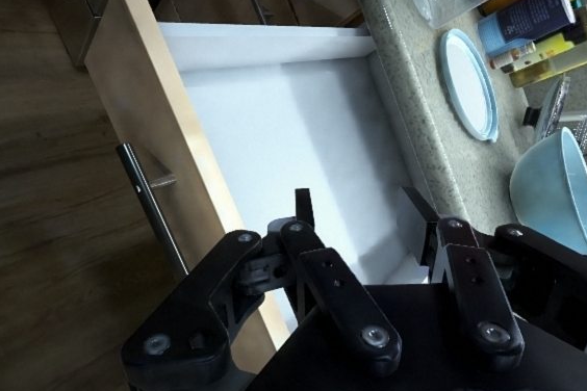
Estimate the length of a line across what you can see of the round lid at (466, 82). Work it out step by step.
True span ≈ 19.1 cm
Endpoints: (449, 30), (486, 139)
Span in pixels = √((486 − 449)² + (139 − 30)²) = 115 px
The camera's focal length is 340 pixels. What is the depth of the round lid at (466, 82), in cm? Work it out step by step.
Depth = focal length × true span ÷ span in pixels = 340 × 19.1 ÷ 115 = 56.5 cm
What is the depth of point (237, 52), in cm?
36.8
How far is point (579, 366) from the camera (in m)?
0.072
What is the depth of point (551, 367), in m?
0.071
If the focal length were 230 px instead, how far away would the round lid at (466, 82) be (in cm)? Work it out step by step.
Depth = focal length × true span ÷ span in pixels = 230 × 19.1 ÷ 115 = 38.2 cm
